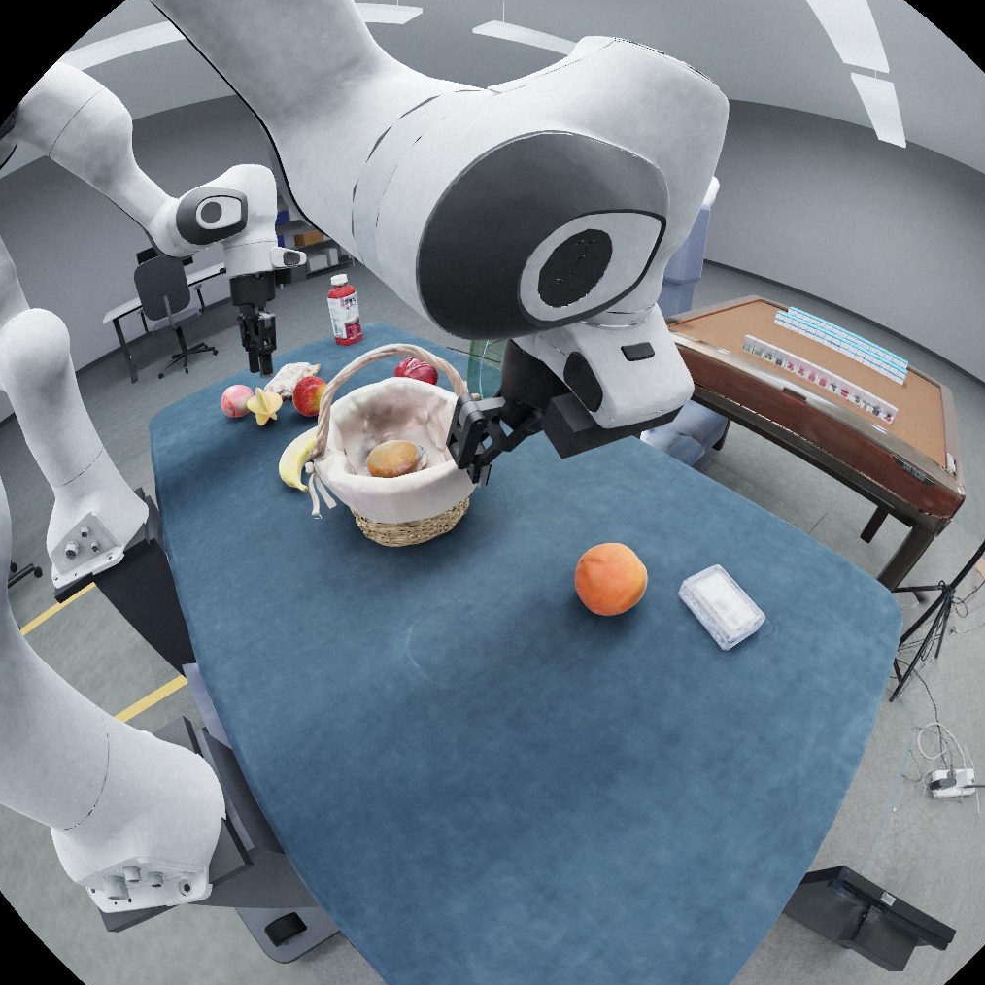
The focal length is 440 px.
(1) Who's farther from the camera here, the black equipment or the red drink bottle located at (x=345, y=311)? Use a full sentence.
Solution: Depth comparison of the black equipment and the red drink bottle located at (x=345, y=311): the farther is the red drink bottle.
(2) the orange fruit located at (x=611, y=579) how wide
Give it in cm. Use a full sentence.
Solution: The real width of the orange fruit located at (x=611, y=579) is roughly 7.2 cm.
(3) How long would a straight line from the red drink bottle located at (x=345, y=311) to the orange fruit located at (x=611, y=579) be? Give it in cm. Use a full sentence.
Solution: A string stretched from the red drink bottle located at (x=345, y=311) to the orange fruit located at (x=611, y=579) would measure 94.0 cm.
